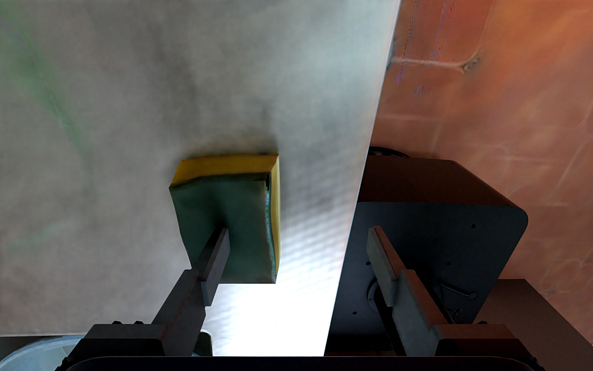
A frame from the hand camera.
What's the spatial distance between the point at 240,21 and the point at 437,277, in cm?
85.3cm
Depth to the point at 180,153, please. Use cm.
20.4cm
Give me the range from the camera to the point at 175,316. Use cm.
11.3cm
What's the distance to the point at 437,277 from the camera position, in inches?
32.2in
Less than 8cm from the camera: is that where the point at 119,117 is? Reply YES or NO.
NO
